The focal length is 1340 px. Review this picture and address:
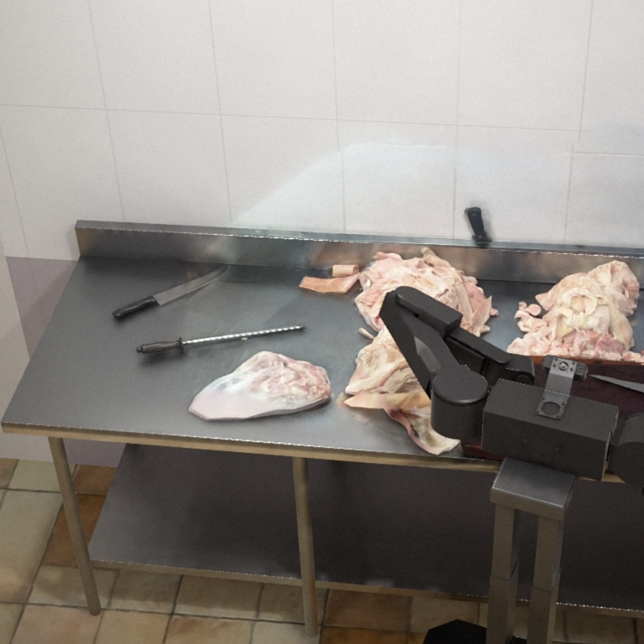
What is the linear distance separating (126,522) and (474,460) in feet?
4.114

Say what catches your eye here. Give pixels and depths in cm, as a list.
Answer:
- sharpening steel [165, 345]: 351.8 cm
- large knife [168, 296]: 371.3 cm

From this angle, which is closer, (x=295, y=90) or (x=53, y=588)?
(x=295, y=90)

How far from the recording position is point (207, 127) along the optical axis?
141.32 inches

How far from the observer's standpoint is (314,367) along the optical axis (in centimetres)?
345.8

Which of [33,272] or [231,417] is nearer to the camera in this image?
[231,417]

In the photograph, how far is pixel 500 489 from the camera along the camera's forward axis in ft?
9.102

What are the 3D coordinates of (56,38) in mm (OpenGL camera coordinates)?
(-688, 736, -3484)

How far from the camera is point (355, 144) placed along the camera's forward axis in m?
3.552

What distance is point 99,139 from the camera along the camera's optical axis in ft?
12.031

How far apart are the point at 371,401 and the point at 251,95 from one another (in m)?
0.866

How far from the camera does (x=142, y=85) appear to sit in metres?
3.537

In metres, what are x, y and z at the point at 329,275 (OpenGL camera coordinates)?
(0.020, 0.131, -3.771)

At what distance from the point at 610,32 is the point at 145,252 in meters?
1.439

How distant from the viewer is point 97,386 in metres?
3.448

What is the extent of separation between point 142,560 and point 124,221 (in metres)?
0.975

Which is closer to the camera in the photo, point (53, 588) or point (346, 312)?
point (346, 312)

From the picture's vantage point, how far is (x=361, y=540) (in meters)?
3.893
